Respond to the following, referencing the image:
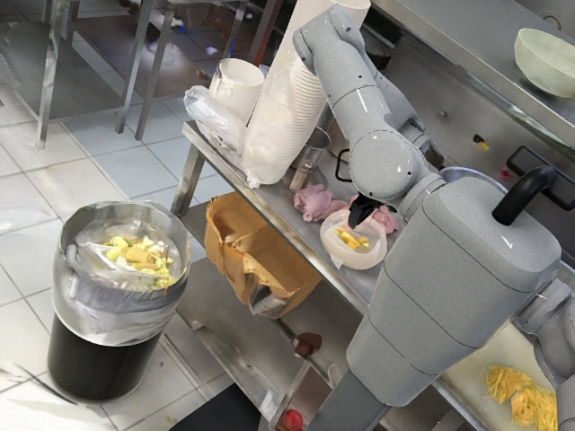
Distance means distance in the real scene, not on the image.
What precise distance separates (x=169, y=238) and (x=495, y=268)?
47.35 inches

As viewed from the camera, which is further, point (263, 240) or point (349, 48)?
point (263, 240)

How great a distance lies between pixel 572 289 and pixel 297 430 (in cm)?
88.3

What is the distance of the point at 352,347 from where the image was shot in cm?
116.9

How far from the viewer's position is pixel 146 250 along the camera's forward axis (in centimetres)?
186.0

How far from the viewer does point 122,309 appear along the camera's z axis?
1634 millimetres

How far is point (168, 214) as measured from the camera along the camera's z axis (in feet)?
6.243

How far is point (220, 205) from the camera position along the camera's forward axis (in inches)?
71.62

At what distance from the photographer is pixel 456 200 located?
95.4cm

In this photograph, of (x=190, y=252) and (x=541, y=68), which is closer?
(x=541, y=68)

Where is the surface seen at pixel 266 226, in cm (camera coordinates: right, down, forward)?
(-6.1, 3.2, 182.7)

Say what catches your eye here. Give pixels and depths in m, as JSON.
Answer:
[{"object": "trash bin", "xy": [134, 283], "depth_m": 1.735}, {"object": "purple pink cloth", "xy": [311, 204], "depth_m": 1.607}, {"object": "translucent container", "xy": [378, 236], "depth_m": 1.585}, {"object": "small shaker", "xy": [301, 181], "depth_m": 1.650}, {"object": "cream bowl", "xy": [533, 57], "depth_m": 1.219}]

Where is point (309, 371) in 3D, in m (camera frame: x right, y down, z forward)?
(0.072, 0.512, 2.085)

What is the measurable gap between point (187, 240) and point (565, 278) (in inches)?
41.27

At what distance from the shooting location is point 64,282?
5.368ft

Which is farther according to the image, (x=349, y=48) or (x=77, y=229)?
(x=77, y=229)

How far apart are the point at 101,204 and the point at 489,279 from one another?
1250 millimetres

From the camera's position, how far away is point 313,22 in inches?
46.00
